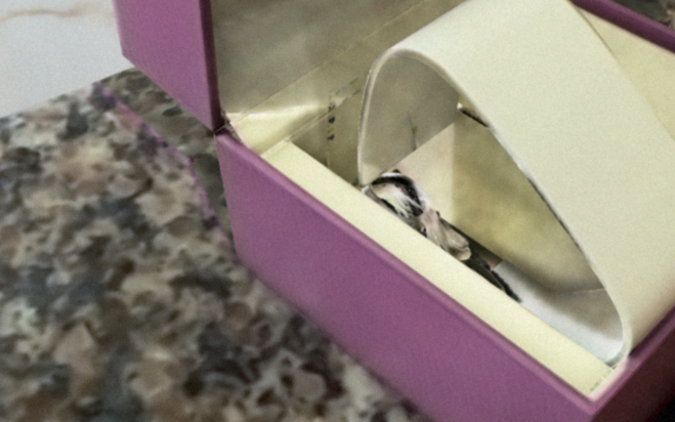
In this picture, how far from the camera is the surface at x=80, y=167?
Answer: 27.7 centimetres
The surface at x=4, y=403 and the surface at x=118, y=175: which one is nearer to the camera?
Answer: the surface at x=4, y=403
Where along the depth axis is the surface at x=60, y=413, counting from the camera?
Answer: 22.0 centimetres
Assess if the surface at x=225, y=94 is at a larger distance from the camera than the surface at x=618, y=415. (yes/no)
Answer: yes
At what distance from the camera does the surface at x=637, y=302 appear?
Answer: 16.5 centimetres
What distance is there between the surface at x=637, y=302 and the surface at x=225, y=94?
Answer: 10.4 centimetres
